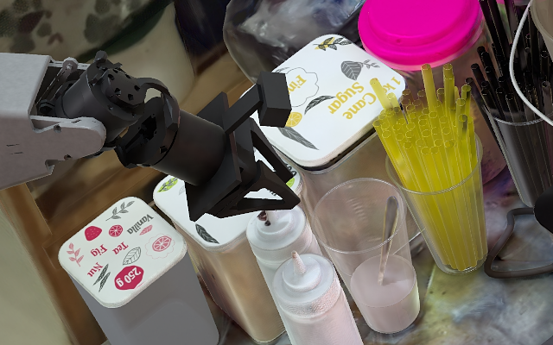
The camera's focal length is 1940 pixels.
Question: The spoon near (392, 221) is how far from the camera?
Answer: Close to 1.9 m.

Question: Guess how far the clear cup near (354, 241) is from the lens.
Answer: Roughly 1.9 m from the viewpoint.

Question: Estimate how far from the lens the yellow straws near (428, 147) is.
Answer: The camera is 1.8 m from the yellow straws near (428, 147).

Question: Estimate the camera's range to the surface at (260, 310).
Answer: Close to 2.0 m.

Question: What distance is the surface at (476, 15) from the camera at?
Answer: Approximately 1.9 m.

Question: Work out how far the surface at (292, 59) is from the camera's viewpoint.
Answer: The camera is 2.0 m from the surface at (292, 59).

